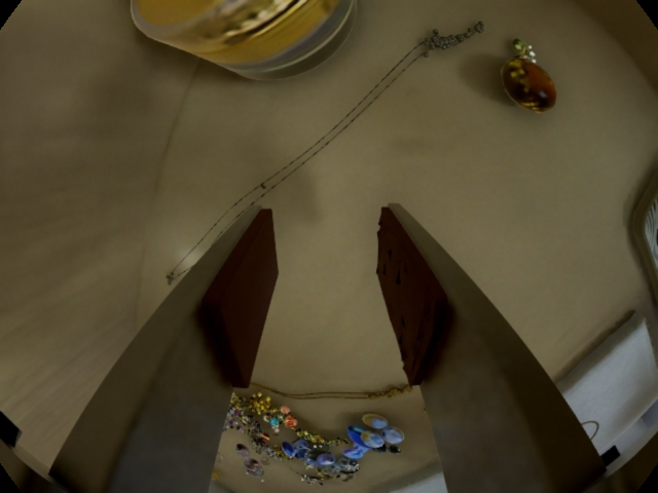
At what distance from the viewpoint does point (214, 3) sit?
0.040 meters

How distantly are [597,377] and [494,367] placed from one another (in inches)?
6.81

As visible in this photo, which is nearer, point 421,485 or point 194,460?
point 194,460

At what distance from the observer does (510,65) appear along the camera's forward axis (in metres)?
0.064

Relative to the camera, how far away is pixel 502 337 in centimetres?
2.6

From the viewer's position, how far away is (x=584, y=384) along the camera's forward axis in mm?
95

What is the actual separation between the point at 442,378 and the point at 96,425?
0.144 ft

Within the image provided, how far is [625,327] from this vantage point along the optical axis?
3.34 inches

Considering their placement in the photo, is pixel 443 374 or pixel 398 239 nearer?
pixel 443 374

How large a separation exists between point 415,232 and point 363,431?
0.458ft

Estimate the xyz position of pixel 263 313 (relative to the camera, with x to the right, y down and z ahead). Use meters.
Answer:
(-0.015, 0.016, 0.061)

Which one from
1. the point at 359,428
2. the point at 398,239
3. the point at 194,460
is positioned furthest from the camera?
the point at 359,428

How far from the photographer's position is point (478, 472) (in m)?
0.020

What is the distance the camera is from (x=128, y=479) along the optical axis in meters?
0.013

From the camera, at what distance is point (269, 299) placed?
6.8 centimetres

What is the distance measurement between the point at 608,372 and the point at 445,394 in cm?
17.2

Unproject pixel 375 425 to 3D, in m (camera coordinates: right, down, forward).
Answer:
(0.028, 0.106, 0.135)
